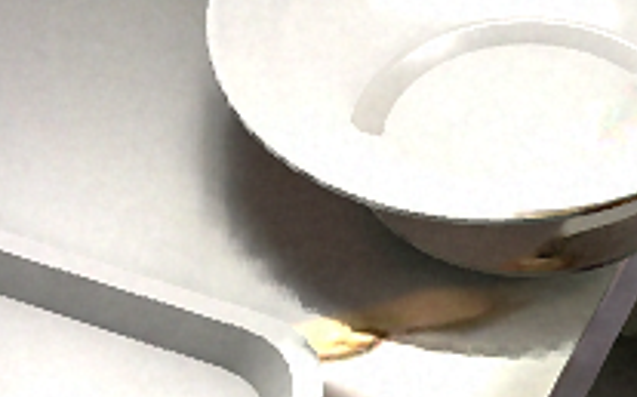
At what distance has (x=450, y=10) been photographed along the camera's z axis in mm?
1075

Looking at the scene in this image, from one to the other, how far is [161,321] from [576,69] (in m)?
0.18

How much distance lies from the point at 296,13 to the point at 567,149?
110 millimetres

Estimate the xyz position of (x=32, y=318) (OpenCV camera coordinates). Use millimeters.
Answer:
(-94, 39, 988)

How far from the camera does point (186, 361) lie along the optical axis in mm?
973

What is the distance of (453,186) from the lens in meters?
1.01

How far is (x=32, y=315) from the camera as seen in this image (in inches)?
38.94

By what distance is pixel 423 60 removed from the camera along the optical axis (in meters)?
1.05

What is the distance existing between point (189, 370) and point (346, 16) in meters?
0.16

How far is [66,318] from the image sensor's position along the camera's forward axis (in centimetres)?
98.8

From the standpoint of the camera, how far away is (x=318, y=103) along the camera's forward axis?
3.395 feet

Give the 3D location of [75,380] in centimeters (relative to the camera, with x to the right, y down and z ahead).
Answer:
(-7.8, 5.8, 96.9)

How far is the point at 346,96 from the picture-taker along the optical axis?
3.425 feet

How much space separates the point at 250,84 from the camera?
1.02 m

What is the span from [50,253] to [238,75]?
0.296 ft

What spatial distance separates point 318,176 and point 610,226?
3.95 inches

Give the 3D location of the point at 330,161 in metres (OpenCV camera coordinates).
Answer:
(0.004, -0.012, 1.001)
